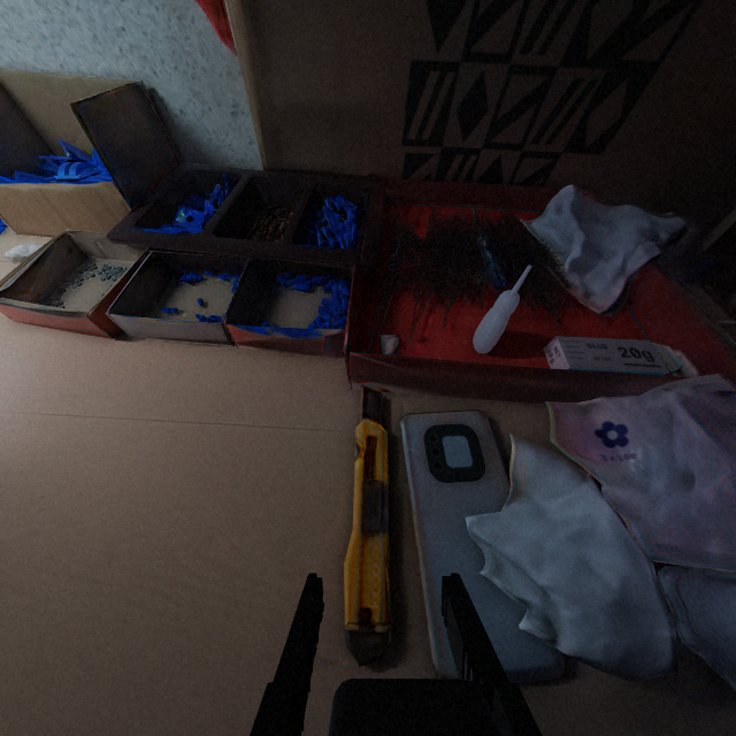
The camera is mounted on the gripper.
**Question:** For this image, determine the depth of the crumpled white sheet at x=543, y=521. Report lengths in inches. Reply in plain English.
**Answer:** The crumpled white sheet at x=543, y=521 sits about 7.1 in away.

**Question:** For this image, determine the depth of the yellow utility knife at x=372, y=637. Report lengths in inches. Reply in plain English.
**Answer:** The yellow utility knife at x=372, y=637 sits about 6.2 in away.

**Question:** For this image, determine the depth of the white cloth at x=611, y=248. Report lengths in inches. Reply in plain English.
**Answer:** The white cloth at x=611, y=248 sits about 13.3 in away.

**Question:** For this image, determine the depth of pixel x=599, y=359. Report lengths in inches. Reply in plain English.
**Answer:** Pixel x=599, y=359 sits about 9.9 in away.

**Question:** For this image, determine the depth of pixel x=592, y=421. Report lengths in inches. Reply in plain English.
**Answer:** Pixel x=592, y=421 sits about 8.8 in away.

